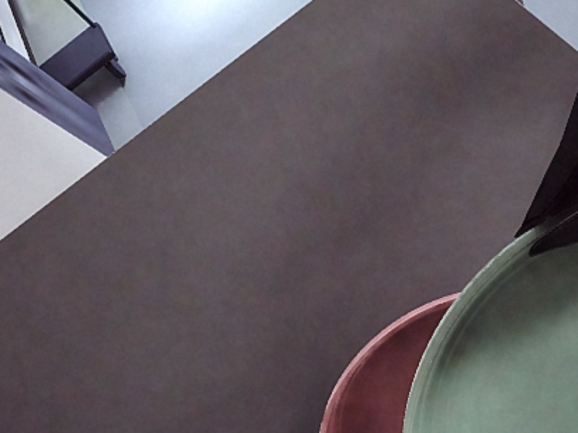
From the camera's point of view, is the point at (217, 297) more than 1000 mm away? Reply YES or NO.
NO

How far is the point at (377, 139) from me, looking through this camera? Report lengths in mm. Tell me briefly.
I'd estimate 498 mm.

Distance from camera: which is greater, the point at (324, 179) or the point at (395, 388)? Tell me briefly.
My answer is the point at (324, 179).

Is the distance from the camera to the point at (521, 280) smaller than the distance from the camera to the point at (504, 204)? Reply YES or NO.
YES

